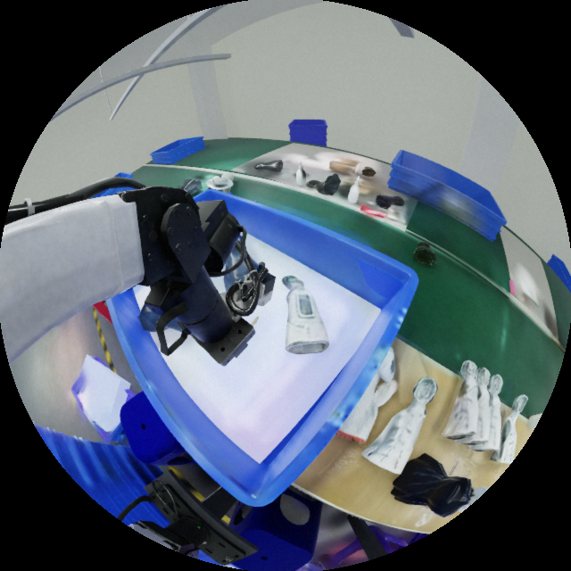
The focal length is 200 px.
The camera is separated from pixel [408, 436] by 20 centimetres.
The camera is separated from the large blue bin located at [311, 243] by 39 centimetres.
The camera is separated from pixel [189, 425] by 19 centimetres.
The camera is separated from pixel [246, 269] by 39 centimetres.
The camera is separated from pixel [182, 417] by 20 centimetres.
